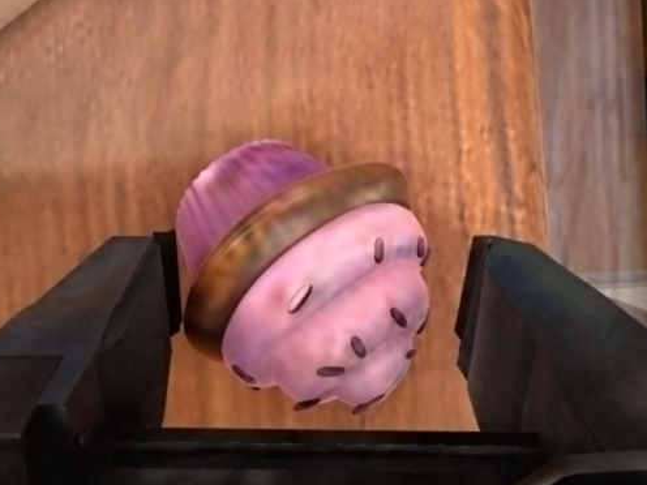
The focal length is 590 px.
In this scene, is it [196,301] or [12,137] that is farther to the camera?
[12,137]

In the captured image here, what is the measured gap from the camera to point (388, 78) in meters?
0.137

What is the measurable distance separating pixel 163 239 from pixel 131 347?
27 millimetres

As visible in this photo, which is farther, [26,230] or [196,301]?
[26,230]

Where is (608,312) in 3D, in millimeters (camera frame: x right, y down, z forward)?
(37, 9, 76)

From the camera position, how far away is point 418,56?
137mm

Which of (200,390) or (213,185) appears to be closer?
(213,185)

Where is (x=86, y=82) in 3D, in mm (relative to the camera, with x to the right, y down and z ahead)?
(-58, -39, 144)

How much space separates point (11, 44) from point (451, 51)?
10.8 cm

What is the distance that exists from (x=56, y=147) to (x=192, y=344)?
70mm

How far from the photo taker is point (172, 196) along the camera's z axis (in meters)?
0.143

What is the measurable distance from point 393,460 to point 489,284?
3.1 cm

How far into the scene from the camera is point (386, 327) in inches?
3.83

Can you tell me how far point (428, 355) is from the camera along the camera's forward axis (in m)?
0.140

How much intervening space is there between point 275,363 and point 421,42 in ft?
0.272

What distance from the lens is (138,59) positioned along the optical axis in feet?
0.467

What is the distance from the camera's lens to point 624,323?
0.074m

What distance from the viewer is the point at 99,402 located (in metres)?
0.070

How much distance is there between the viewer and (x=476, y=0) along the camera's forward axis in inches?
5.31

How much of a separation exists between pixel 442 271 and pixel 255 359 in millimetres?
58

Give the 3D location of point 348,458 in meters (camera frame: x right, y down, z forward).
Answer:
(0.003, 0.024, 0.068)
